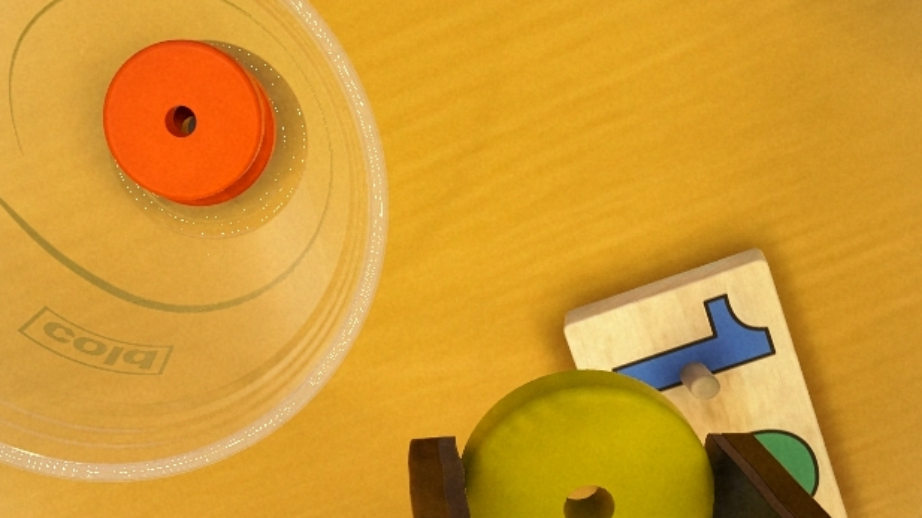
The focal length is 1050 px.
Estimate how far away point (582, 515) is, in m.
0.16
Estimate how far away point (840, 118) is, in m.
0.27
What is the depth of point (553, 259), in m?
0.28
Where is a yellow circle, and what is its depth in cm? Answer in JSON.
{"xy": [541, 418], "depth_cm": 15.2}
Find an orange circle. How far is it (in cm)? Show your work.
Location: (153, 130)
Opposite edges: (103, 119), (264, 119)
Size in the image = 264 − 103 = 161 px
Actual size ≈ 3.8 cm
Distance = focal length × actual size ÷ size in the image = 1050 × 3.8 ÷ 161 = 24.8 cm
